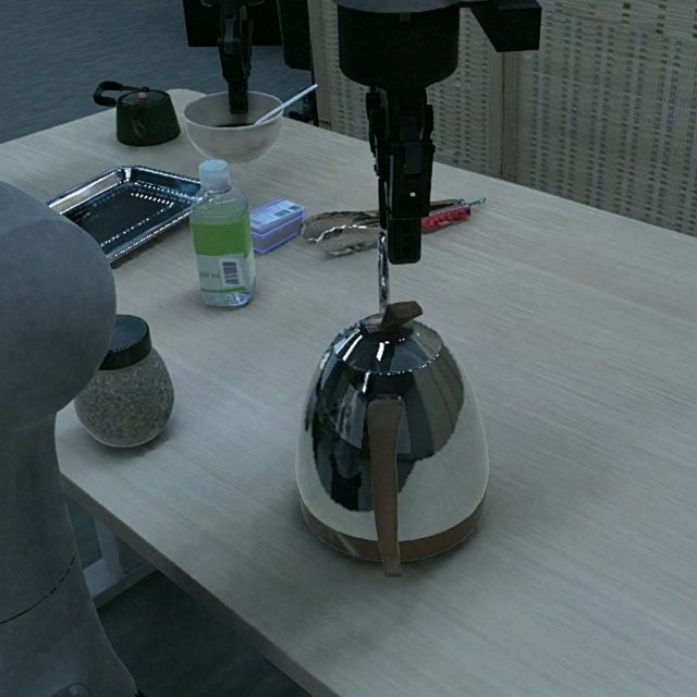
Input: How far apart are the clear bottle at x=231, y=274 and the dark pot at x=155, y=122 in real space, point to point?
Output: about 0.52 m
Input: The dark pot at x=155, y=122 is it farther from camera than the clear bottle at x=231, y=274? (Y/N)
Output: Y
Input: Could you estimate how far the glass jar at x=139, y=408 is from the camera?
Output: about 0.92 m
Input: Less than 3.2 m between the lens and point x=599, y=149? (Y/N)
Output: Y
Input: Check which of the silver kettle lid at x=400, y=339 and point x=607, y=9 is farther from the camera.
Output: point x=607, y=9
Input: If I'm looking through this camera, how far away is point x=541, y=126?
Output: about 1.98 m
Input: Estimate how far from the lens point x=680, y=94 is.
Output: about 1.74 m
Input: Determine the distance from the silver kettle lid at x=400, y=339 to the glass jar at x=139, y=408.
Output: about 0.27 m
